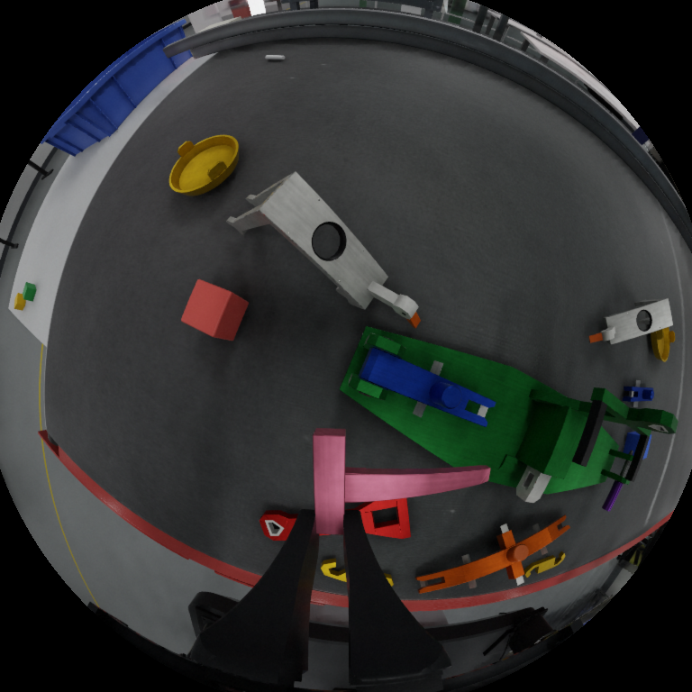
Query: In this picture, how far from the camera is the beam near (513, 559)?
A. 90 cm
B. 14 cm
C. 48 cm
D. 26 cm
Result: B.
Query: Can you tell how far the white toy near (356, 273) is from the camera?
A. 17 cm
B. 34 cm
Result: A.
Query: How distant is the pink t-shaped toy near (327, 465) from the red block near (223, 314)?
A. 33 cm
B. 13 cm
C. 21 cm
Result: B.
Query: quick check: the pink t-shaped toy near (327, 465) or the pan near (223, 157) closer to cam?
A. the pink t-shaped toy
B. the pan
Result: A.
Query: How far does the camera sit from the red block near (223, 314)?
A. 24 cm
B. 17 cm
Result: B.
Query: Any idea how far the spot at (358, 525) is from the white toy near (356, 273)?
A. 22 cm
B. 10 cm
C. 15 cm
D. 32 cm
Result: C.
